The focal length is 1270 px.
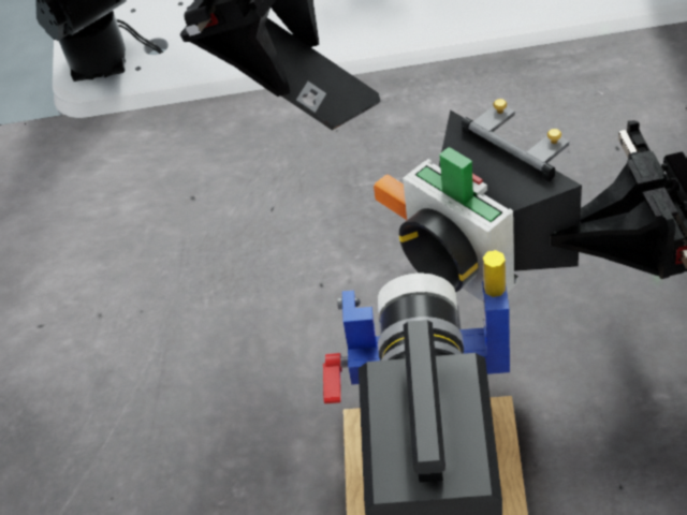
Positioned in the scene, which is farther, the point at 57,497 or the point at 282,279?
the point at 282,279

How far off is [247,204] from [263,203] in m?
0.015

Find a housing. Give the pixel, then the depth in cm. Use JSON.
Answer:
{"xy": [502, 230], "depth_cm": 86.6}

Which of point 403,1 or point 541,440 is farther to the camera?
point 403,1

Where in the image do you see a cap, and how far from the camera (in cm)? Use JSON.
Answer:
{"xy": [402, 290], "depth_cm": 85.0}

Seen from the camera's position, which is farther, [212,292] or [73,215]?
[73,215]

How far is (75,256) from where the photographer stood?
3.744 ft

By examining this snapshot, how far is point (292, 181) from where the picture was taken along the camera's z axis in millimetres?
1172

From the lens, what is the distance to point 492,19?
1273 mm

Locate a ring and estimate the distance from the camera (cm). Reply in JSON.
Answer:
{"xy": [449, 255], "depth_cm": 92.3}

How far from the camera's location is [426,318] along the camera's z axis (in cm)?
83.0

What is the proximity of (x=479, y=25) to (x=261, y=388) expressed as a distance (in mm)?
463

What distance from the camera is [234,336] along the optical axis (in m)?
1.066

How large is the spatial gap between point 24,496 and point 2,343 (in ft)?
0.508

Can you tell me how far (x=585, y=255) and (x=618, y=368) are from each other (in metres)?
0.117

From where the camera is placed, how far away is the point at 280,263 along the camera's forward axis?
1.111 metres

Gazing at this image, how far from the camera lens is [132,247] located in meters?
1.141

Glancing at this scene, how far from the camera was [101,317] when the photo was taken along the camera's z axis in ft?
3.591

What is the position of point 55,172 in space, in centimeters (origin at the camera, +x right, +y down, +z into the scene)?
(-27.5, -8.2, 121.2)

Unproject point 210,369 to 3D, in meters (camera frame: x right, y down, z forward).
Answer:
(-0.109, 0.093, 1.047)
